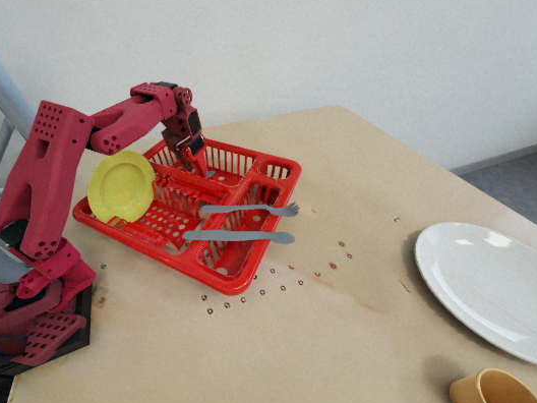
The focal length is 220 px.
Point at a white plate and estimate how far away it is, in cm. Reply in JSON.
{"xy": [502, 312], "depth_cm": 28.2}
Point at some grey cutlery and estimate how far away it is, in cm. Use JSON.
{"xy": [205, 209], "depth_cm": 32.5}
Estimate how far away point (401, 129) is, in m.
1.05
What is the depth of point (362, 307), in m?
0.29
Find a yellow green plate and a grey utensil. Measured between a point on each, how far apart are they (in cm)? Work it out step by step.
Yellow green plate: at (109, 197), depth ≈ 35.3 cm
Grey utensil: at (205, 235), depth ≈ 29.2 cm
Offset in the image plane ≈ 17.3 cm
Depth offset = 35.3 - 29.2 = 6.1 cm
Total distance = √(offset in the image plane² + depth offset²) = √(17.3² + 6.1²) = 18.3 cm
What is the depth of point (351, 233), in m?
0.38
